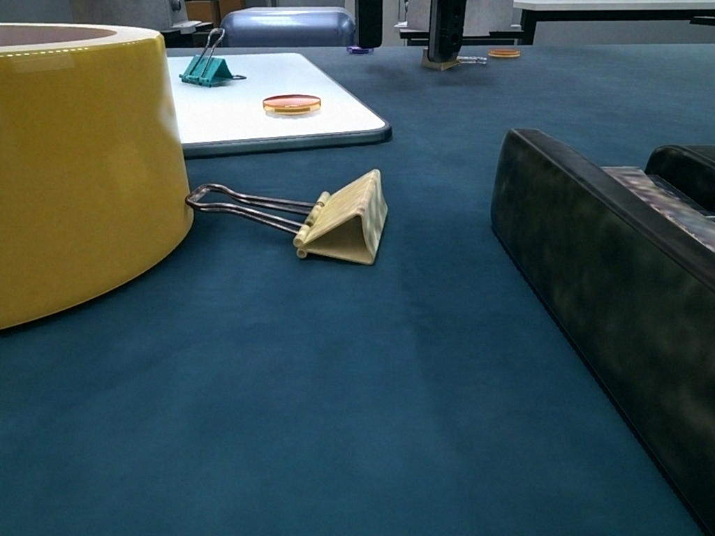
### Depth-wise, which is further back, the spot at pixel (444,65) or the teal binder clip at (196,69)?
Looks like the spot at pixel (444,65).

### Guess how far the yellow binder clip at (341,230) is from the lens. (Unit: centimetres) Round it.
The camera is 13 cm from the yellow binder clip at (341,230).

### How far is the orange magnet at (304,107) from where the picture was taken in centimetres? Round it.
That's 22 cm.

